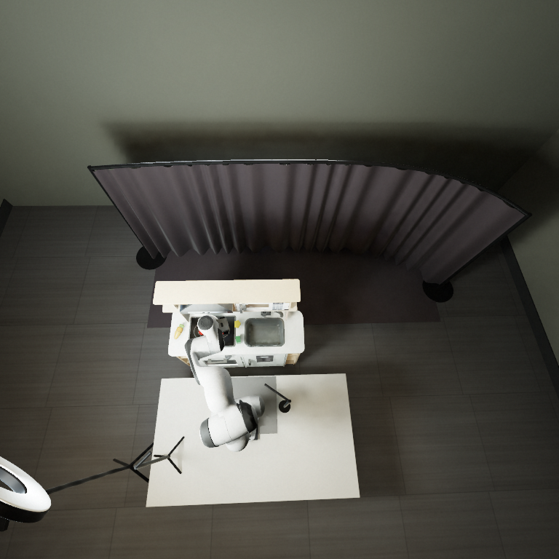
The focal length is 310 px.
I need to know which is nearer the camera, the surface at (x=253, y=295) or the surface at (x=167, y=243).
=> surface at (x=253, y=295)
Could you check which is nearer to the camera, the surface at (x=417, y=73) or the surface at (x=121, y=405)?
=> surface at (x=417, y=73)
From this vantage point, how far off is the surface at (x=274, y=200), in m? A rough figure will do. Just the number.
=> 2.2
